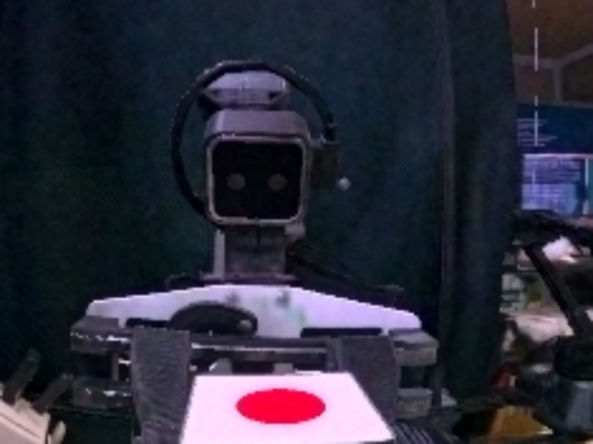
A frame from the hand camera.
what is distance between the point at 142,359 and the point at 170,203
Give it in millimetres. 613
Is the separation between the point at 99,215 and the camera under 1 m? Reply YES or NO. YES
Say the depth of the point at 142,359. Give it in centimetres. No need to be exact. 14
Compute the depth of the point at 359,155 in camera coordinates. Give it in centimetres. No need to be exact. 71
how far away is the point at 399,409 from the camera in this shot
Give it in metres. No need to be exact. 0.19
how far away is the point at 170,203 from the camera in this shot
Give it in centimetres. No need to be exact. 73
